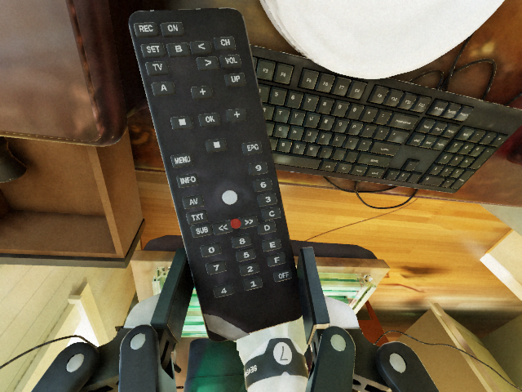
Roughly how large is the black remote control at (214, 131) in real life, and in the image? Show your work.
Physical size ≈ 15.8 cm
Edges: (183, 9), (264, 329)
Size in pixels = √((264 − 183)² + (329 − 9)²) = 330 px
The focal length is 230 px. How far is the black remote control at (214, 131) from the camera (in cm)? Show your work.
Distance from the camera = focal length × physical size ÷ size in pixels = 230 × 15.8 ÷ 330 = 11.0 cm
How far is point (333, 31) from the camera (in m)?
0.219
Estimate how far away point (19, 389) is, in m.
0.644
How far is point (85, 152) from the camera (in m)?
0.282
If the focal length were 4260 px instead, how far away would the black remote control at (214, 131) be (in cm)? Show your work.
Distance from the camera = focal length × physical size ÷ size in pixels = 4260 × 15.8 ÷ 330 = 204.0 cm
